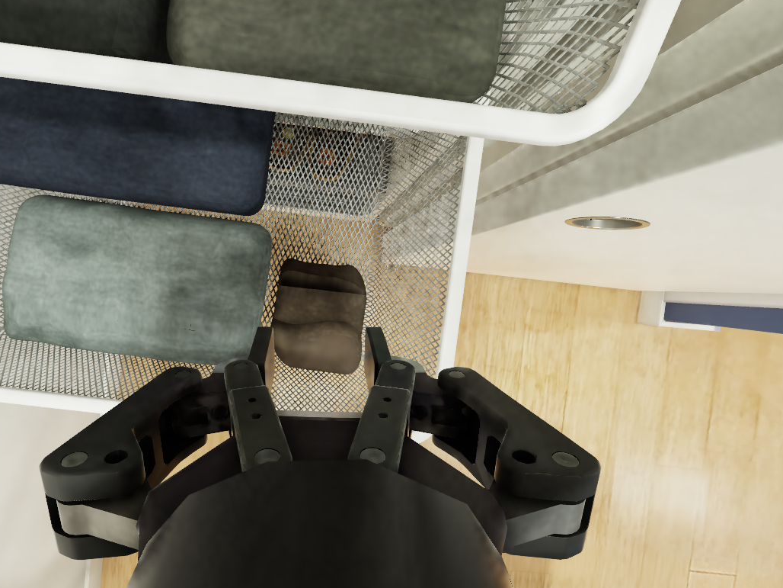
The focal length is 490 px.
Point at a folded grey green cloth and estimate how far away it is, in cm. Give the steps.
Pixel: (101, 297)
Edges: (6, 264), (264, 299)
Size in pixels = sqrt((264 - 6)**2 + (299 - 264)**2) = 260 px
True size ~ 23.1 cm
Distance = focal length * true size / size in pixels = 490 * 23.1 / 260 = 43.5 cm
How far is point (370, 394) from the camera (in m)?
0.144
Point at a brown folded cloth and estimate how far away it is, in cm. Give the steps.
Pixel: (318, 294)
Edges: (312, 370), (325, 263)
Size in pixels = sqrt((325 - 312)**2 + (370 - 263)**2) = 108 px
True size ~ 10.7 cm
Distance = focal length * true size / size in pixels = 490 * 10.7 / 108 = 48.5 cm
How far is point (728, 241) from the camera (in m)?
0.436
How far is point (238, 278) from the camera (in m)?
0.439
